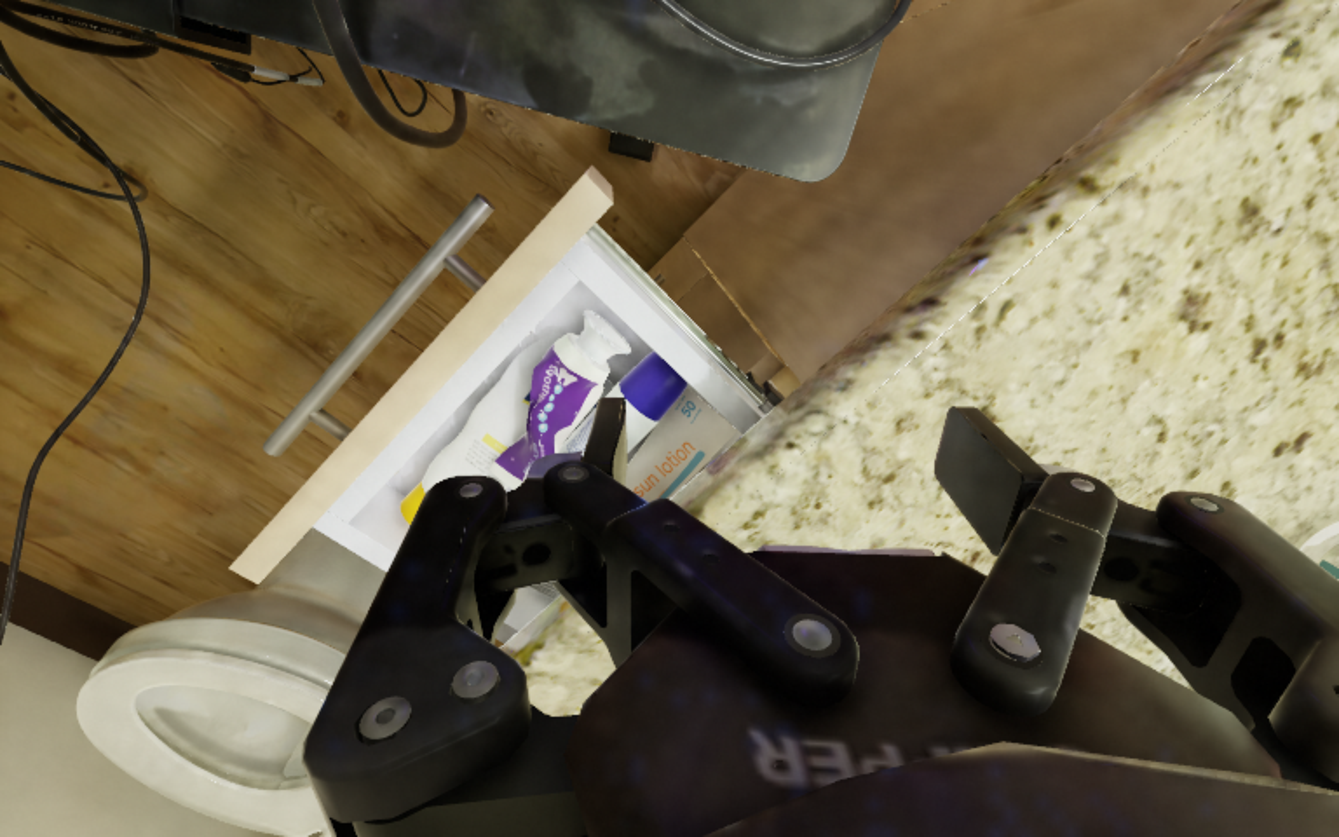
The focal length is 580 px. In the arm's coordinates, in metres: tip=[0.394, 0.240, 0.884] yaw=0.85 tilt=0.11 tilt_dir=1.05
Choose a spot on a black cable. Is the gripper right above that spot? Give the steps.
Black cable: at (32, 28)
Where the gripper would land: (637, 189)
Offset right in the picture ≈ -0.351 m
Offset up in the picture ≈ 0.118 m
Picture right, in the arm's axes = (cos(yaw), sin(yaw)) = (cos(0.85), sin(0.85)) = (0.660, 0.751)
Picture up, in the arm's axes = (-sin(yaw), cos(yaw)) = (-0.751, 0.660)
Move = offset right × picture right + offset up × picture up = -0.351 × (0.660, 0.751) + 0.118 × (-0.751, 0.660) = (-0.320, -0.186) m
Target = tip + move = (0.394, 0.240) + (-0.320, -0.186) = (0.074, 0.054) m
Distance to move = √((-0.320)² + (-0.186)²) = 0.370 m
Lined up (within 0.02 m)? 0.370 ≥ 0.02, so no
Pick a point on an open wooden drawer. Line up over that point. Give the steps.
Open wooden drawer: at (454, 367)
Where the gripper would land: (637, 189)
Offset right in the picture ≈ -0.127 m
Offset up in the picture ≈ -0.034 m
Picture right, in the arm's axes = (cos(yaw), sin(yaw)) = (cos(0.85), sin(0.85)) = (0.660, 0.751)
Picture up, in the arm's axes = (-sin(yaw), cos(yaw)) = (-0.751, 0.660)
Move = offset right × picture right + offset up × picture up = -0.127 × (0.660, 0.751) + (-0.034) × (-0.751, 0.660) = (-0.058, -0.118) m
Target = tip + move = (0.394, 0.240) + (-0.058, -0.118) = (0.336, 0.122) m
Distance to move = √((-0.058)² + (-0.118)²) = 0.131 m
Lined up before moving (within 0.02 m)? 0.131 ≥ 0.02, so no
